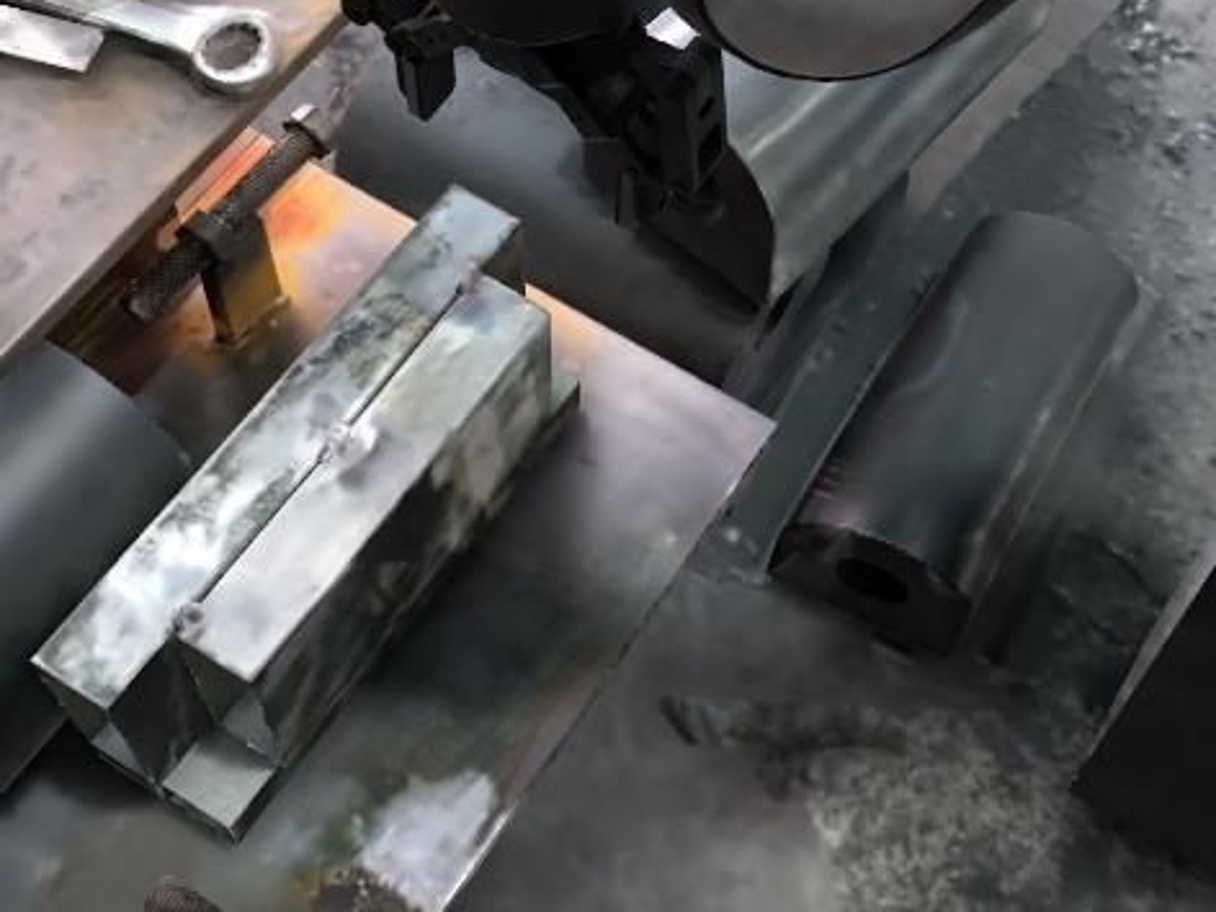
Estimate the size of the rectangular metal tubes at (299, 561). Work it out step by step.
True size: about 26.0 cm
Endpoints: (118, 769), (530, 299)
Size in the image = sqrt((530 - 118)^2 + (769 - 299)^2) = 625 px
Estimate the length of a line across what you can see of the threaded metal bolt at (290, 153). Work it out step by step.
True size: about 7.2 cm
Endpoints: (223, 221), (328, 116)
Size in the image = sqrt((328 - 223)^2 + (221 - 116)^2) = 148 px
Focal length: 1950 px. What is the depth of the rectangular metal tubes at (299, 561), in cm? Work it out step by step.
Distance from the camera = focal length * true size / size in the image = 1950 * 26.0 / 625 = 81.1 cm
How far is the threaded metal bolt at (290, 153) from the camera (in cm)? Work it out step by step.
Distance from the camera = focal length * true size / size in the image = 1950 * 7.2 / 148 = 94.9 cm
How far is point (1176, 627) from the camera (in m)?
1.076
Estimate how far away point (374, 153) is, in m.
1.216
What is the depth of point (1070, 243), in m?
1.385
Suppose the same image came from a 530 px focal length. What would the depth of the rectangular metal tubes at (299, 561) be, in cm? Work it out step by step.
Distance from the camera = focal length * true size / size in the image = 530 * 26.0 / 625 = 22.0 cm
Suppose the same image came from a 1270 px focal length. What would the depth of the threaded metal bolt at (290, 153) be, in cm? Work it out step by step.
Distance from the camera = focal length * true size / size in the image = 1270 * 7.2 / 148 = 61.8 cm
